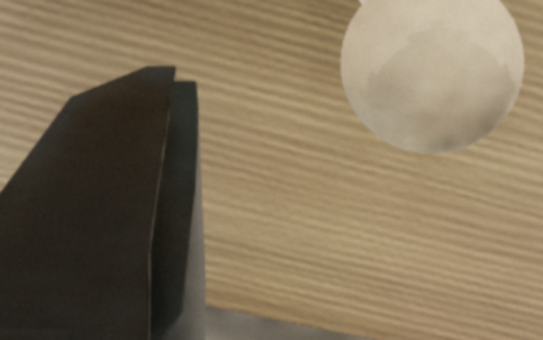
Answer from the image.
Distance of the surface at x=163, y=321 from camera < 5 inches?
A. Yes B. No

A

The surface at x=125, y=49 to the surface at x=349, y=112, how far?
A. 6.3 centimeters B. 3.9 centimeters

B

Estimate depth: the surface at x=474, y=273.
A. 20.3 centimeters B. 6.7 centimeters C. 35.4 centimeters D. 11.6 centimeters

A

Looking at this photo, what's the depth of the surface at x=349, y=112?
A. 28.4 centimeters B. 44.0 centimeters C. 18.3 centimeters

C

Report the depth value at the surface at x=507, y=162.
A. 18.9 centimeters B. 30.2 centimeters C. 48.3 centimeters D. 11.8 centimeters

A

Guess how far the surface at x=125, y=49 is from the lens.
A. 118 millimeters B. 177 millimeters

B

